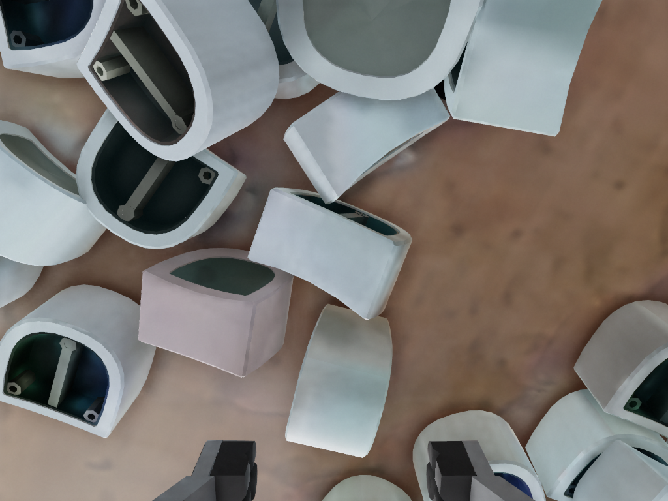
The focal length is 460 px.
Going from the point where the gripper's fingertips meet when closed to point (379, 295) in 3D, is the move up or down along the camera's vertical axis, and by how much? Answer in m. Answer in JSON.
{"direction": "up", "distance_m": 0.050}

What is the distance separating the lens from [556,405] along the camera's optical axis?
199mm

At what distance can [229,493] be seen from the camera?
124 millimetres

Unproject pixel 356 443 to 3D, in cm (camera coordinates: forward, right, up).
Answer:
(15.9, 0.8, -6.7)

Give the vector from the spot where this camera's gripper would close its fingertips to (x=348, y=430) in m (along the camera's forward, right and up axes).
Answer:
(0.013, 0.003, 0.003)

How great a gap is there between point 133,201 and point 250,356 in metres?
0.064

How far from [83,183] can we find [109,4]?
0.194 feet

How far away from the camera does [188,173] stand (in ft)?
0.522

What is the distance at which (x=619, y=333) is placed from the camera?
18.0cm

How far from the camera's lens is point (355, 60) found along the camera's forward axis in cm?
12.1

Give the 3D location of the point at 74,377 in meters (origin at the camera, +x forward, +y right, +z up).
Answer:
(0.177, -0.100, -0.049)

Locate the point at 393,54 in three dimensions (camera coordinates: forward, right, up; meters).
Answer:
(0.118, 0.015, 0.050)

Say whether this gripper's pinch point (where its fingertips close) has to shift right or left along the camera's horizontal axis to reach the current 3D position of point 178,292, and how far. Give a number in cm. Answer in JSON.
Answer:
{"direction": "left", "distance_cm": 5.4}

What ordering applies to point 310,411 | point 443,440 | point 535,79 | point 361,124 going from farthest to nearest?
point 443,440, point 310,411, point 361,124, point 535,79

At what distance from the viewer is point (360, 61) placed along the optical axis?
12.1cm

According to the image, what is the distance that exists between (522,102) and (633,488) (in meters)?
0.137

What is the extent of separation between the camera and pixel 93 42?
123 millimetres

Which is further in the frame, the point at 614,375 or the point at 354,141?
the point at 614,375

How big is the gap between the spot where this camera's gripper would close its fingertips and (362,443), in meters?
0.017

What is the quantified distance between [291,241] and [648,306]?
0.481 ft

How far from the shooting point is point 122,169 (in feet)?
0.517

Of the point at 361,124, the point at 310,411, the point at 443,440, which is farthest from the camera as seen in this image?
the point at 443,440

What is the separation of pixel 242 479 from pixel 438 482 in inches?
2.11

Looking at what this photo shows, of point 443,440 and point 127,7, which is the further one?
point 443,440

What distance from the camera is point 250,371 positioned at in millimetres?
149

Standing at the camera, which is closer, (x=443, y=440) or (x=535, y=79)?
(x=535, y=79)
